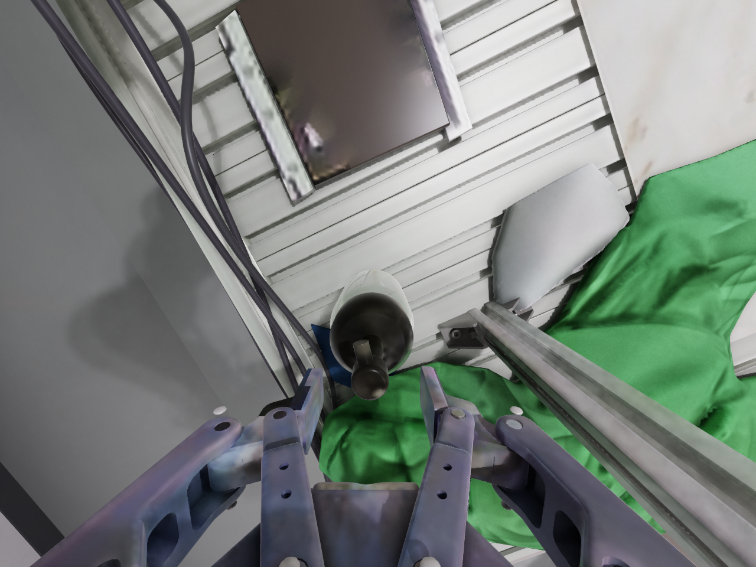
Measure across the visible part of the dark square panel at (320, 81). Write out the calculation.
Real size ≈ 18.2 cm
Edges: (251, 109), (442, 33)
Apparent size = √((442 − 251)² + (109 − 33)²) = 206 px
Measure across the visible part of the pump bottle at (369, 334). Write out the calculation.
Real size ≈ 5.7 cm
Edges: (329, 333), (413, 336)
Apparent size = √((413 − 329)² + (336 − 333)²) = 84 px
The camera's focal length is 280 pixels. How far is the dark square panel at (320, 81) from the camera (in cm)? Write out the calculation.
Depth = focal length × real size ÷ apparent size = 280 × 18.2 ÷ 206 = 24.7 cm
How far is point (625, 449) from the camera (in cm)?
11.4
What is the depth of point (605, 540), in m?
0.063
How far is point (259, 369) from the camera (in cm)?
112.4
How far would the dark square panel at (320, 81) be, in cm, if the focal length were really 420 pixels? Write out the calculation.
Depth = focal length × real size ÷ apparent size = 420 × 18.2 ÷ 206 = 37.1 cm
